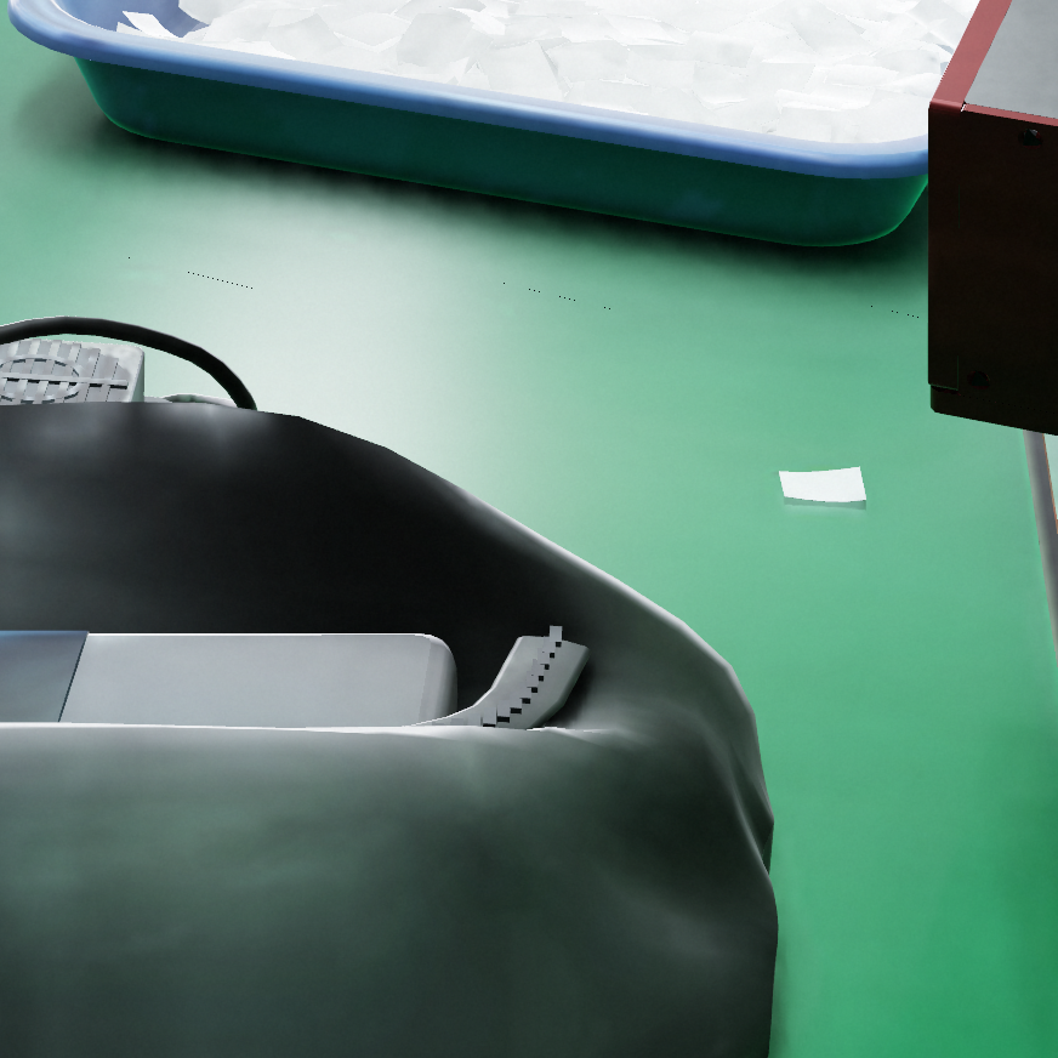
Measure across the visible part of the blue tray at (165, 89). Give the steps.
True size ~ 21.7 cm
Edges: (49, 49), (915, 202)
Size in the image = sqrt((915 - 49)**2 + (202 - 49)**2) = 879 px
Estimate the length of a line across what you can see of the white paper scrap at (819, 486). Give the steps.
True size ~ 1.8 cm
Edges: (782, 489), (862, 484)
Size in the image = sqrt((862 - 782)**2 + (489 - 484)**2) = 80 px
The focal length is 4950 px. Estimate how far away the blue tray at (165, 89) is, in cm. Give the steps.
Depth = focal length * true size / size in the image = 4950 * 21.7 / 879 = 122.2 cm
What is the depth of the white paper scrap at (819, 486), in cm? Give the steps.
Depth = focal length * true size / size in the image = 4950 * 1.8 / 80 = 111.4 cm
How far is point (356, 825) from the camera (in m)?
0.826
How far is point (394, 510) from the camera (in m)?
0.919
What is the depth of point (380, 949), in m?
0.814
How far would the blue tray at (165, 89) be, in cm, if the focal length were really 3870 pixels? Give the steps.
Depth = focal length * true size / size in the image = 3870 * 21.7 / 879 = 95.5 cm
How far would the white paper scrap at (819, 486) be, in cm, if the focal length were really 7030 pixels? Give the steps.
Depth = focal length * true size / size in the image = 7030 * 1.8 / 80 = 158.2 cm
